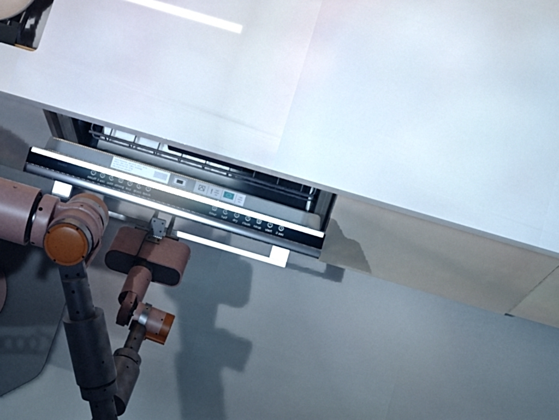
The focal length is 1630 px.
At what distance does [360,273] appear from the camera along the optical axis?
387.3 centimetres

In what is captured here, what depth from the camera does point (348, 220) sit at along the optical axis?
10.858ft

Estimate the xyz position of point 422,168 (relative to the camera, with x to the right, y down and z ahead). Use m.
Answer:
(0.268, -0.077, 3.055)

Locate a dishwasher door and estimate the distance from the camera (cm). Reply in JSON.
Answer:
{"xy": [53, 166], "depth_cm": 312.0}

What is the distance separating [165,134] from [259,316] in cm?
89.9

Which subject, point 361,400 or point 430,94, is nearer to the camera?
point 430,94

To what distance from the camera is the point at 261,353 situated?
3821 millimetres

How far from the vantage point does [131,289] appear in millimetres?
2925

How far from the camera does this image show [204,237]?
387.6 cm

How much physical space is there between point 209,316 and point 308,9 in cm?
98.6

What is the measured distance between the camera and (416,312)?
151.92 inches

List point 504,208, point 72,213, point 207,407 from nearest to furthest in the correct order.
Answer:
1. point 72,213
2. point 504,208
3. point 207,407

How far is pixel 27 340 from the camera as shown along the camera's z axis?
3783mm

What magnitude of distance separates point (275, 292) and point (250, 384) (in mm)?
226

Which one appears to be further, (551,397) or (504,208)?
(551,397)

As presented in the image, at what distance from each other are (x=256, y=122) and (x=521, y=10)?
559mm

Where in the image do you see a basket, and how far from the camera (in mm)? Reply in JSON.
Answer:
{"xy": [164, 153], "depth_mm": 3561}

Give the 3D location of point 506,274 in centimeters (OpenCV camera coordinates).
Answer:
(47.1, 13.4, 337.0)

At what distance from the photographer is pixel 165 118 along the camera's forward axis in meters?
3.054
